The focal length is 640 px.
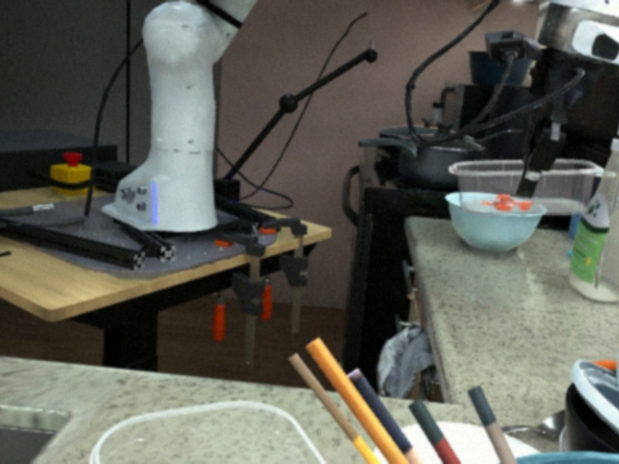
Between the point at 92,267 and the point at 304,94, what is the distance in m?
0.645

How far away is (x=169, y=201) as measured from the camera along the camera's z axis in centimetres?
113.2

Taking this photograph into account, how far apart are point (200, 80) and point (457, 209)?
0.501 metres

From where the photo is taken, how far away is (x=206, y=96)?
110.6cm

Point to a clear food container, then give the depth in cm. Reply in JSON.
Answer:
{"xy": [484, 188], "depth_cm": 81.8}

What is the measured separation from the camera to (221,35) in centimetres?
112.8

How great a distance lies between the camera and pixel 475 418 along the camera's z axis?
0.587 metres

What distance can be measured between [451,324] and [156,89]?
63.8cm

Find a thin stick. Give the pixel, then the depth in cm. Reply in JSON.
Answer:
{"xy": [430, 431], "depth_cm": 30.6}

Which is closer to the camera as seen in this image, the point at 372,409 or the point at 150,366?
the point at 372,409

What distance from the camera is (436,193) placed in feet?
4.467

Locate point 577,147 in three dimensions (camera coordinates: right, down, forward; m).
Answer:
(0.738, -0.233, 1.726)

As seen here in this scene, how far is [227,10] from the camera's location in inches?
43.68

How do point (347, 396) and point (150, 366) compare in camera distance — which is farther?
point (150, 366)

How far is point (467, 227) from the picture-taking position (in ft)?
3.713

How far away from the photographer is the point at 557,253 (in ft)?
3.853

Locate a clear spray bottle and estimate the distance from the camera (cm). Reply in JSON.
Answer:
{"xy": [614, 233], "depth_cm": 89.6}

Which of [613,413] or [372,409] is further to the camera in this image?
[613,413]

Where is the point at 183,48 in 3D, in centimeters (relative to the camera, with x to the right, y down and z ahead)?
(-19.7, -28.8, 100.8)

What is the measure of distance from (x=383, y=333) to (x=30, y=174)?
872 millimetres
